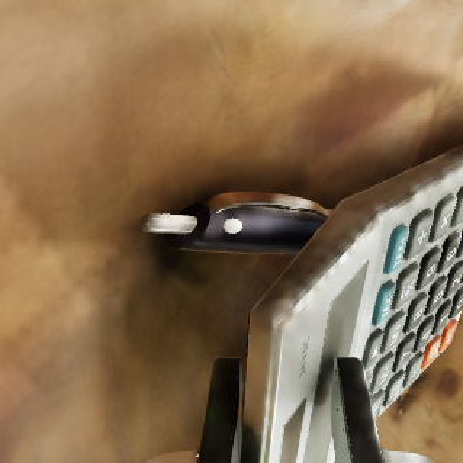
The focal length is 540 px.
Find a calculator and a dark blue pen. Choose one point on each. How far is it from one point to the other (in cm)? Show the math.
Calculator: pixel (376, 250), depth ≈ 13.6 cm
Dark blue pen: pixel (256, 231), depth ≈ 13.2 cm
Offset in the image plane ≈ 3.0 cm
Depth offset = 13.6 - 13.2 = 0.4 cm
Total distance = √(offset in the image plane² + depth offset²) = √(3.0² + 0.4²) = 3.0 cm
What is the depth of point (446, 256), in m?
0.175
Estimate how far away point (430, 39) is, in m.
0.143
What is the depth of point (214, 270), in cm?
15.0
